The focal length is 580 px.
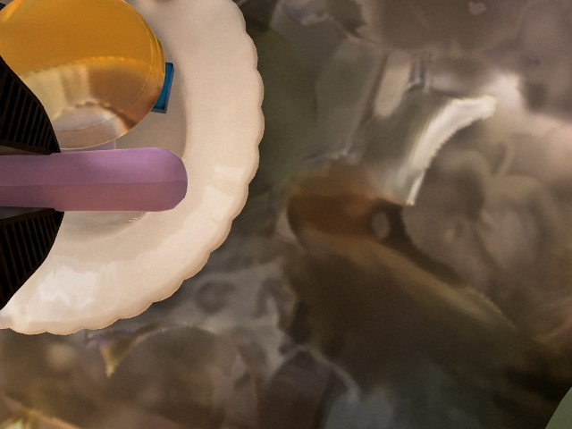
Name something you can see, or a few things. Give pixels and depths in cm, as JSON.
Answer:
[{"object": "purple stick", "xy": [151, 172], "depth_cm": 16.1}]

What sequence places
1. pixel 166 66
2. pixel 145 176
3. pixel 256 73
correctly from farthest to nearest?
pixel 166 66 → pixel 256 73 → pixel 145 176

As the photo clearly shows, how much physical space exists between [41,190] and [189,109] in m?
0.070

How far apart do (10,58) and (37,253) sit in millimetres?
81

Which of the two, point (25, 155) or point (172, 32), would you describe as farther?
point (172, 32)

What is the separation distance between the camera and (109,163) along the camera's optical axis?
16.3 centimetres

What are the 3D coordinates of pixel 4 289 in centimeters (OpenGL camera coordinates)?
(-7.2, -1.9, -14.8)

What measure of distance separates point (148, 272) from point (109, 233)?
0.035 m

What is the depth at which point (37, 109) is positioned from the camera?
161 millimetres

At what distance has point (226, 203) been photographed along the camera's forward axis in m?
0.199

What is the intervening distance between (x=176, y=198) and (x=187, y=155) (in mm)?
53

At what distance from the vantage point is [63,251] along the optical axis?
22.1 cm

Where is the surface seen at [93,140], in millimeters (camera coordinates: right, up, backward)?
(-68, 26, -207)

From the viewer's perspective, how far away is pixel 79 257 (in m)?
0.217

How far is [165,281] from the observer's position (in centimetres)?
20.0

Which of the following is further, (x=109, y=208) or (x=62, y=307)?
(x=62, y=307)

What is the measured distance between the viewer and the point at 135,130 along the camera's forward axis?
246mm

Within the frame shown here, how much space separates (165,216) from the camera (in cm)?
21.2
